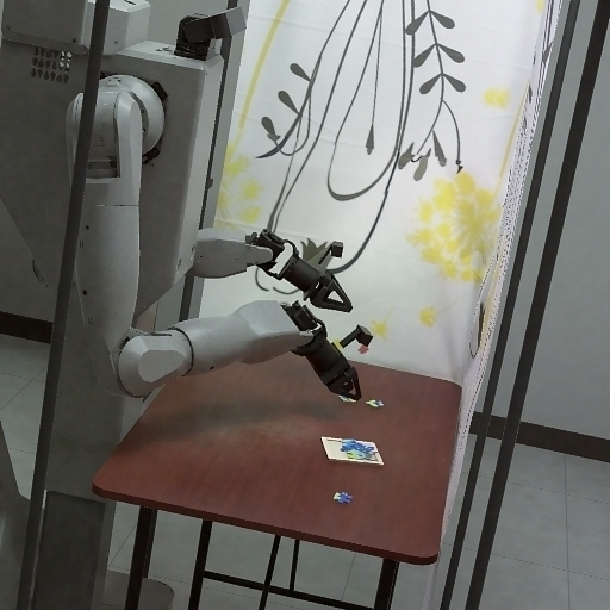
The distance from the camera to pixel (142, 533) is 2.8 m.
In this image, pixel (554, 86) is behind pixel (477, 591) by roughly 0.9 m.
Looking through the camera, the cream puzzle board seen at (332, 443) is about 3.0 m away.
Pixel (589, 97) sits 2.3 m from the camera.
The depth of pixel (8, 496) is 3.2 m.
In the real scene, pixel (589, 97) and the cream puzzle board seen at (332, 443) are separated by 1.0 m, point to point.
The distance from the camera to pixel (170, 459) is 2.8 m.
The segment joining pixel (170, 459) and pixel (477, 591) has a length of 0.6 m.
